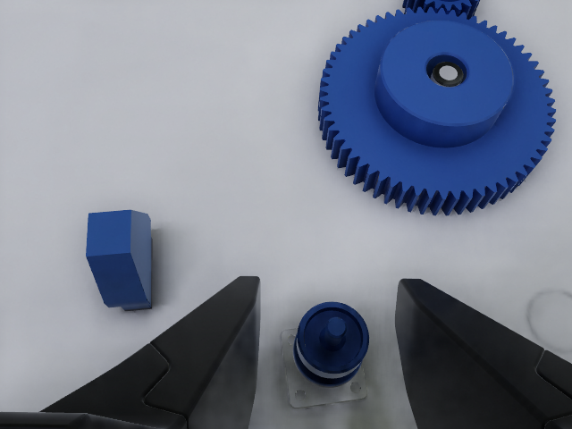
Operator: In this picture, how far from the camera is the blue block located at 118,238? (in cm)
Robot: approximately 11.3cm
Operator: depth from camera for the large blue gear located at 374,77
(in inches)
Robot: approximately 5.9in
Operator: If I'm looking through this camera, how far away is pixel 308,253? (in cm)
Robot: approximately 13.9cm
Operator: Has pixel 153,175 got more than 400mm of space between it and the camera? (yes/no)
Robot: no
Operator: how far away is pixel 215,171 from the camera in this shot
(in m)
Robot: approximately 0.149m
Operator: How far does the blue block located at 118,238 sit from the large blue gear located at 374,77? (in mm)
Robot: approximately 81mm
